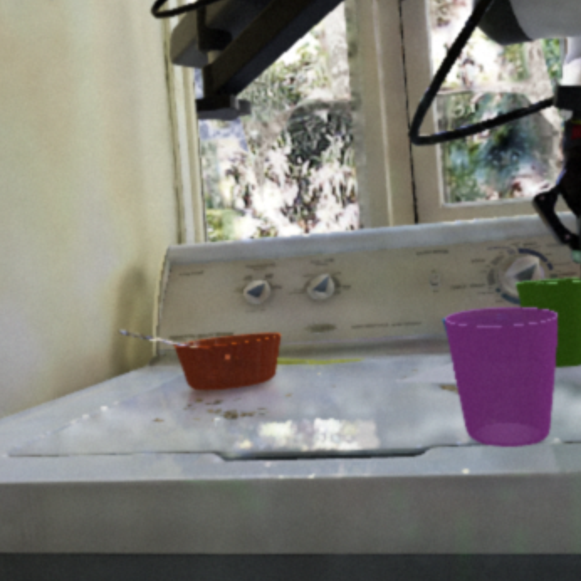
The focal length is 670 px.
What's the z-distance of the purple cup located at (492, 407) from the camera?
0.44 meters
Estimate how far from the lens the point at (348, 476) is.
0.40 meters
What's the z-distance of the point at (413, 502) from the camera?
0.39 meters
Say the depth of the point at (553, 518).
0.37 meters
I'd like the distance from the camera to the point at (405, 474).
0.40 meters
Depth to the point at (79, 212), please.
0.96 meters
